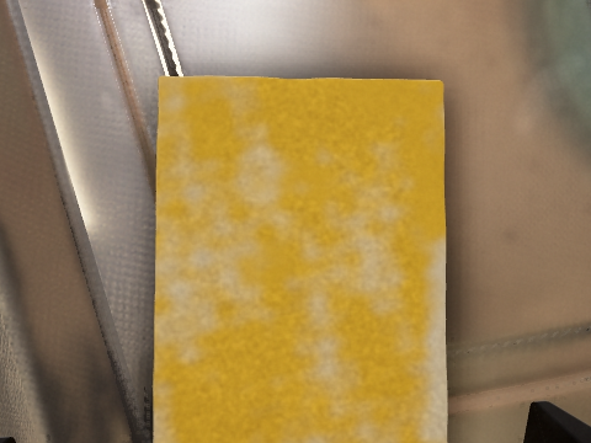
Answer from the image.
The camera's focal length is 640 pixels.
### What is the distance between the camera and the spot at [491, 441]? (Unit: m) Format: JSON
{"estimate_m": 0.180}

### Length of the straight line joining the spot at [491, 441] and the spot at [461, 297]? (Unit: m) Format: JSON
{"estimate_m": 0.041}

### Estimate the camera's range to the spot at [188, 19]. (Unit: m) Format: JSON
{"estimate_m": 0.182}

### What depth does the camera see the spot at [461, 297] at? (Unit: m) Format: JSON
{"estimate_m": 0.181}

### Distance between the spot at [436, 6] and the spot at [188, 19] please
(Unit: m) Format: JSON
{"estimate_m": 0.071}

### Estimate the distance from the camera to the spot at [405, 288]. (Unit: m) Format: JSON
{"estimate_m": 0.162}

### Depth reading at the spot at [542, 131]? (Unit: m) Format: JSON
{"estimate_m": 0.184}

